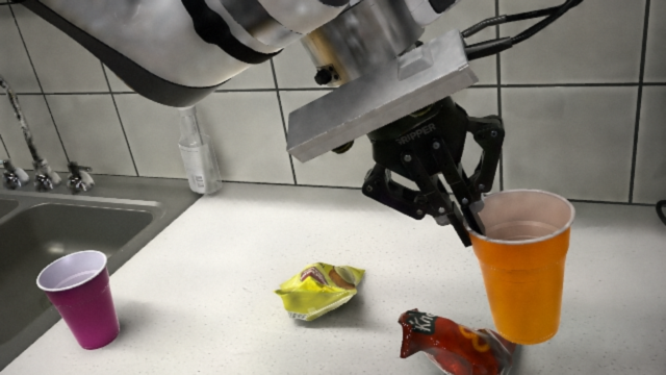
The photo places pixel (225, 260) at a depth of 100 cm.
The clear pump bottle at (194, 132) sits 118 cm from the camera.
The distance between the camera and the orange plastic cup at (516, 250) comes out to 48 cm.
